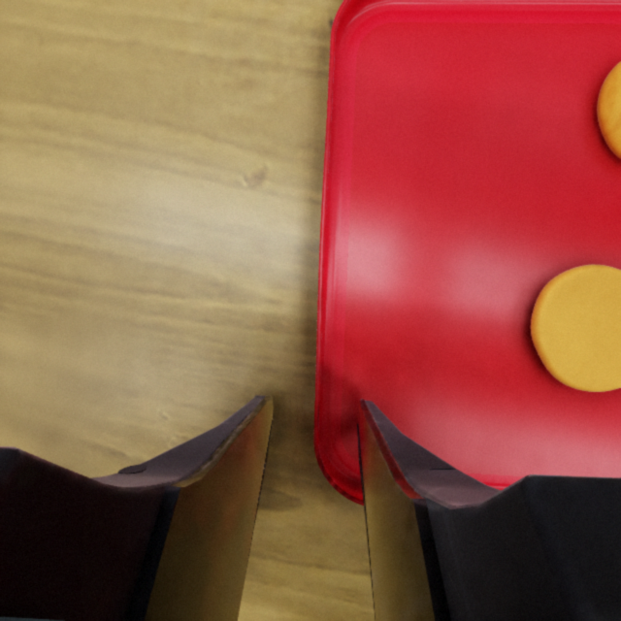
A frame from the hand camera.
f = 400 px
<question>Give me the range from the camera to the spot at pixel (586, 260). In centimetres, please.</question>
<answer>Roughly 15 cm.</answer>
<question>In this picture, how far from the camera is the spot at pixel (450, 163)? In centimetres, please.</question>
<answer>Roughly 15 cm.</answer>
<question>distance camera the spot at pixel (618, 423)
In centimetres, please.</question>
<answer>Roughly 15 cm.</answer>
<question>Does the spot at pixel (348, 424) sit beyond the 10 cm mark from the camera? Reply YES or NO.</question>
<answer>YES.</answer>
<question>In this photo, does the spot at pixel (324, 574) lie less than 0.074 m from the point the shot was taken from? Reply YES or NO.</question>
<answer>NO.</answer>
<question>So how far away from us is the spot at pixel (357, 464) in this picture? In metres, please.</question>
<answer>Roughly 0.15 m.</answer>
